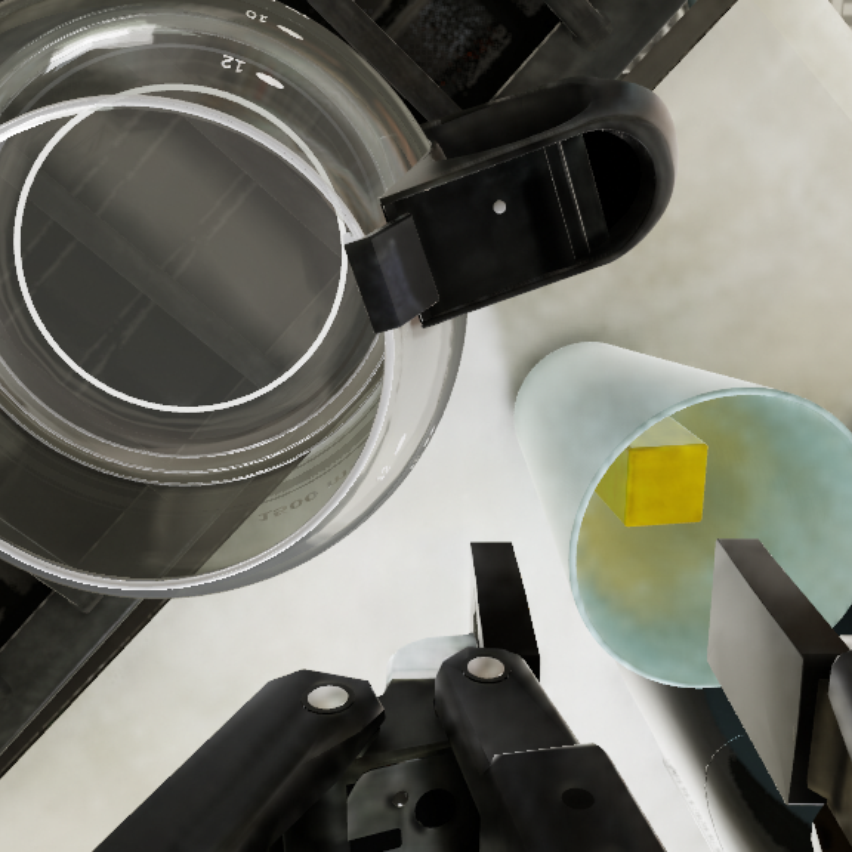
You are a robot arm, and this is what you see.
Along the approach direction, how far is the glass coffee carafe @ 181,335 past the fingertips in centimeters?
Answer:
17.6 cm
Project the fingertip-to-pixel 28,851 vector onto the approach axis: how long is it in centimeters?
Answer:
20.4 cm
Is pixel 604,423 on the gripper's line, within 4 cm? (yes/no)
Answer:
yes
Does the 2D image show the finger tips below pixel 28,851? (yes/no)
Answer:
no
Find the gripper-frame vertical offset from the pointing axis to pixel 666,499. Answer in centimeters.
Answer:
4.1 cm down
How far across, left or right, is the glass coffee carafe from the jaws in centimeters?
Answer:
10.6 cm left
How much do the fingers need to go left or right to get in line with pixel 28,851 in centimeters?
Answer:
18.8 cm left
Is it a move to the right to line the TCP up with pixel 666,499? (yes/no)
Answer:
yes
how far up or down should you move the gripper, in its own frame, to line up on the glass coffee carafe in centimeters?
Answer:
0.5 cm up
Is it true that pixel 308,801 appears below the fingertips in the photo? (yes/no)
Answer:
yes
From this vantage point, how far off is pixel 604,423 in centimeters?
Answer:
28.9 cm
